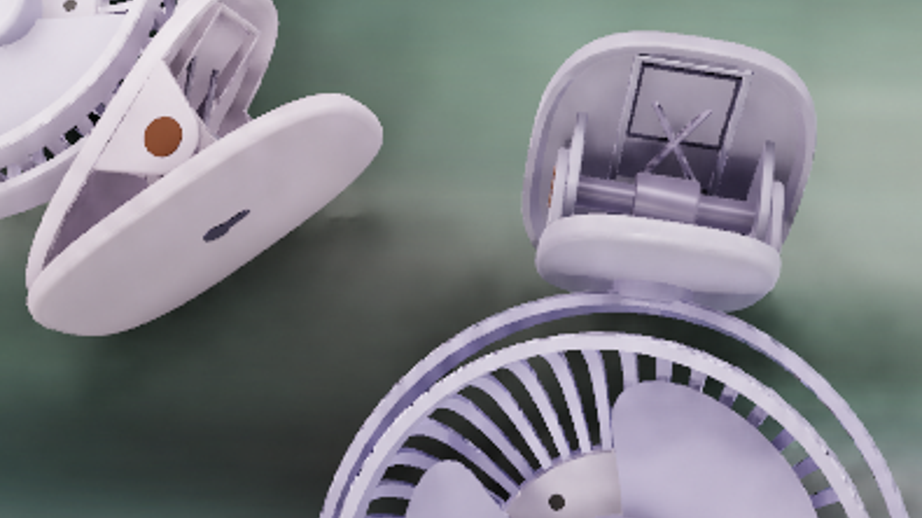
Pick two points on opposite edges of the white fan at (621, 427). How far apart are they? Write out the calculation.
Actual span ~ 12.7 cm
Edge pixels: (362, 427), (865, 427)
Apparent span = 865 - 362 = 503 px
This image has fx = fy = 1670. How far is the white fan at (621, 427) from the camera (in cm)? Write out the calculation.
Depth = focal length * actual span / apparent span = 1670 * 12.7 / 503 = 42.2 cm
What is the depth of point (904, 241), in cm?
49.5
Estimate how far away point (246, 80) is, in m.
0.51
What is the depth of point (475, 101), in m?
0.53
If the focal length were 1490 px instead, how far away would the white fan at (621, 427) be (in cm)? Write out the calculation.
Depth = focal length * actual span / apparent span = 1490 * 12.7 / 503 = 37.6 cm
